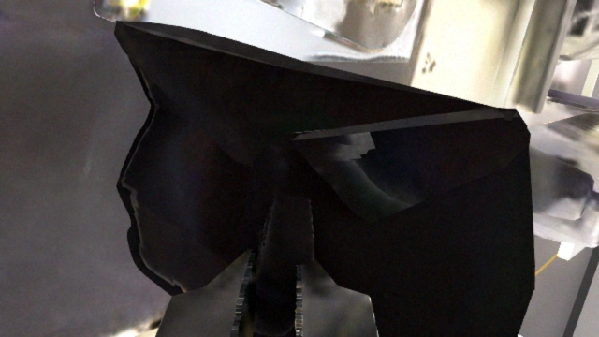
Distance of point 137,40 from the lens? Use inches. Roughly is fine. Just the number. 10
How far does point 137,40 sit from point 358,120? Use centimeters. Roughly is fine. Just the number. 13
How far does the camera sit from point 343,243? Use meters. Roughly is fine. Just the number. 0.14
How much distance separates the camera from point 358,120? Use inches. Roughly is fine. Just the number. 7
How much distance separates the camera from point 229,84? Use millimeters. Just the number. 210
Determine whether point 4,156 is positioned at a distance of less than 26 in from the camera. yes
